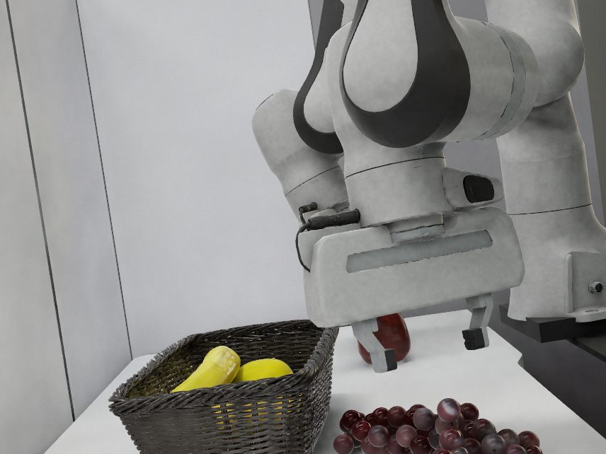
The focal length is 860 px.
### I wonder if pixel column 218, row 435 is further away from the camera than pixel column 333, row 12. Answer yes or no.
no

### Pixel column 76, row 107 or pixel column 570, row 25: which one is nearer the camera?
pixel column 570, row 25

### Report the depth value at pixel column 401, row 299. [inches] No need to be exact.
28 in

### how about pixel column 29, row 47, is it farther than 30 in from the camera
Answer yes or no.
yes

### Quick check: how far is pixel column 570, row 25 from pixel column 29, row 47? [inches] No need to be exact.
28 in

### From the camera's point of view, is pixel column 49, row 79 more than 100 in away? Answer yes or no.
no

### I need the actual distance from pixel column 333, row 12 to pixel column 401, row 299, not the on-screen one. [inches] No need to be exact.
19 in

